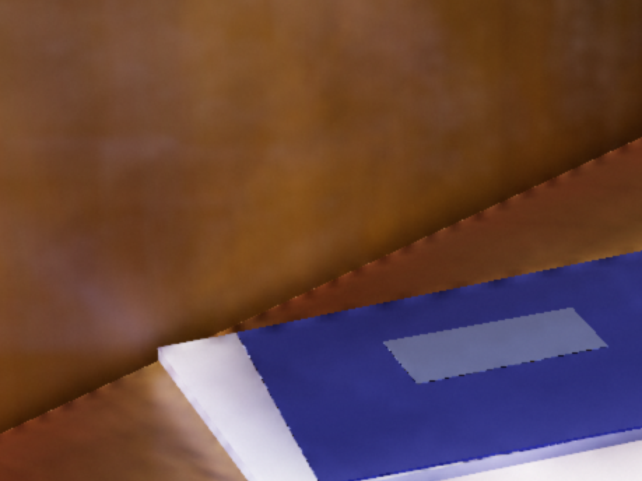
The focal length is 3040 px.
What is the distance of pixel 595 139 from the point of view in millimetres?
581

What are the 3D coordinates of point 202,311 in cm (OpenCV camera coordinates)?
(-2.0, 1.2, 52.4)

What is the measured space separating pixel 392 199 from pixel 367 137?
0.016 m

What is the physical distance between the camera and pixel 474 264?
1.794 feet

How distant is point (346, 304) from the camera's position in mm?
536

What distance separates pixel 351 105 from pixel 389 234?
30 mm

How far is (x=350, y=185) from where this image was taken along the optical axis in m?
0.539

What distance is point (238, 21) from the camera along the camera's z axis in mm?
506

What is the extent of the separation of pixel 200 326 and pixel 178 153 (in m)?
0.035

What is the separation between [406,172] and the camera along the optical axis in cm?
54.8

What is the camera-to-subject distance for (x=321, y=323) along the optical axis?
0.521 metres

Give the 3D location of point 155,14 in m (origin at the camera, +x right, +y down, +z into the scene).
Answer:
(-0.027, -0.036, 0.493)

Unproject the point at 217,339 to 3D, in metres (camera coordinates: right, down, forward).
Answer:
(-0.018, 0.017, 0.518)

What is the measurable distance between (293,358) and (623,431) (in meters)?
0.059

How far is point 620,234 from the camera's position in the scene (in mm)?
556

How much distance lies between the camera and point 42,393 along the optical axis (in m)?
0.505
